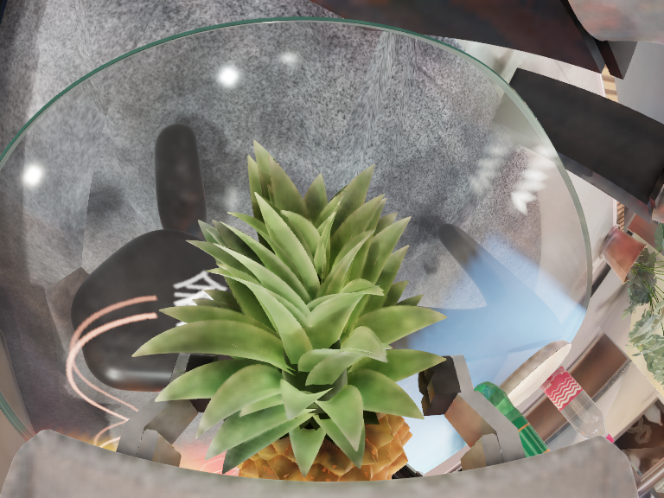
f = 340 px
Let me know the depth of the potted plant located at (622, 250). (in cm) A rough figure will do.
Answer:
133
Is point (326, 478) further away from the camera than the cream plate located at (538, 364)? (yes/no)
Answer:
no
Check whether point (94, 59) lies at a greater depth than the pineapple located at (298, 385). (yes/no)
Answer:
yes
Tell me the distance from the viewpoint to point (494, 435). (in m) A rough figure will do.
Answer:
0.08
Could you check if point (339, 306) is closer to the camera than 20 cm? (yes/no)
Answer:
yes
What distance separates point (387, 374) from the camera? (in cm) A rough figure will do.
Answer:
11
